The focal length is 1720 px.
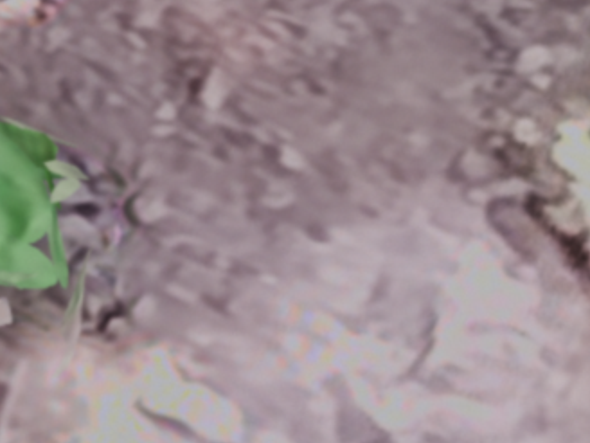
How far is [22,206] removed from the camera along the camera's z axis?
3.028ft

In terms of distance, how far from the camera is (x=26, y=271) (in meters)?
0.90

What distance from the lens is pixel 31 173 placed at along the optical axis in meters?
0.94

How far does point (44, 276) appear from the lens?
0.90 meters

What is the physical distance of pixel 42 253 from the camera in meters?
0.91
